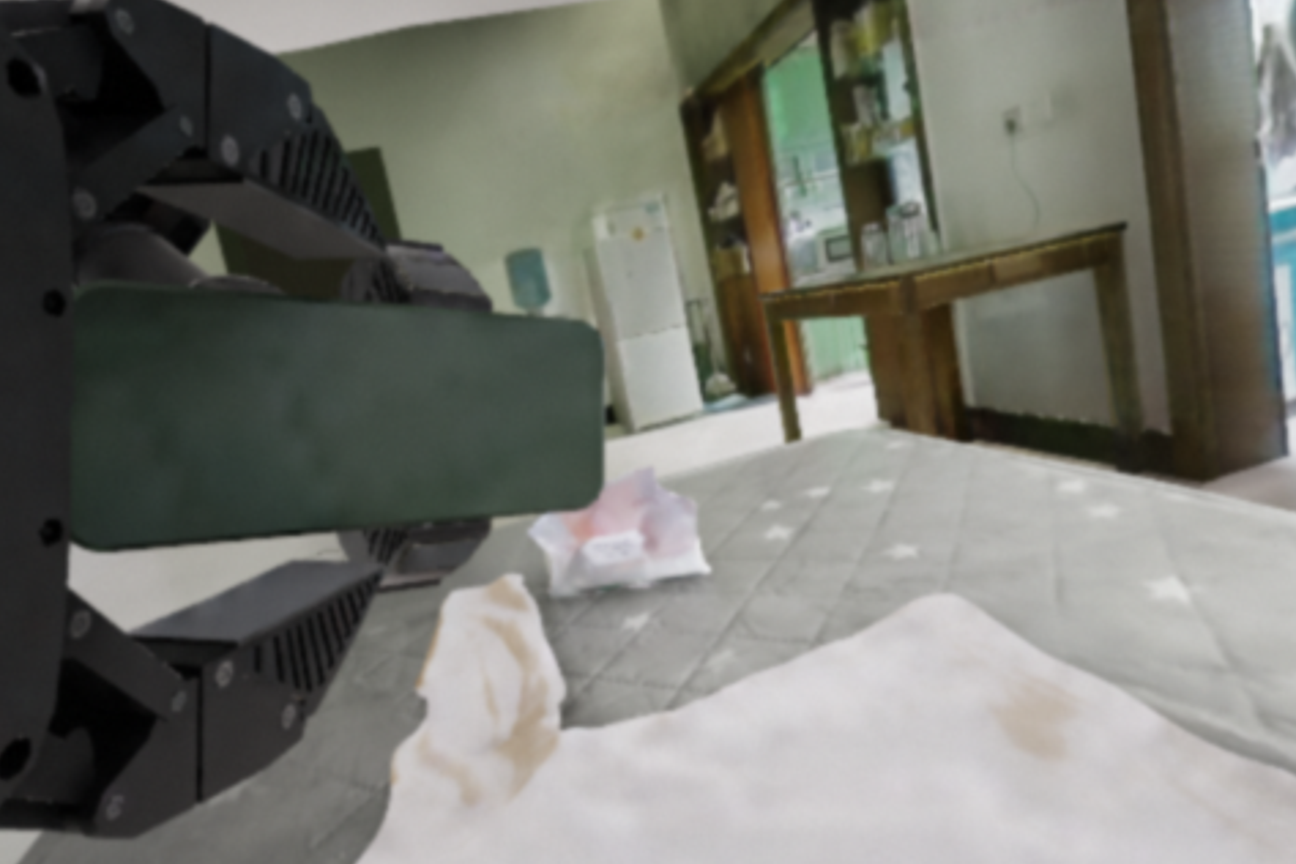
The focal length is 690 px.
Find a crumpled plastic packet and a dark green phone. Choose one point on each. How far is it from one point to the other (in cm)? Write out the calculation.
Crumpled plastic packet: pixel (652, 531), depth ≈ 47.5 cm
Dark green phone: pixel (400, 433), depth ≈ 20.7 cm
Difference across the image ≈ 13.0 cm
Depth difference = 47.5 − 20.7 = 26.8 cm
Straight-line distance = √(difference across the image² + depth difference²) = √(13.0² + 26.8²) = 29.8 cm
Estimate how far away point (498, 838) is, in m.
0.26
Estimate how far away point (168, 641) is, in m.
0.13
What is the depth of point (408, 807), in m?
0.30
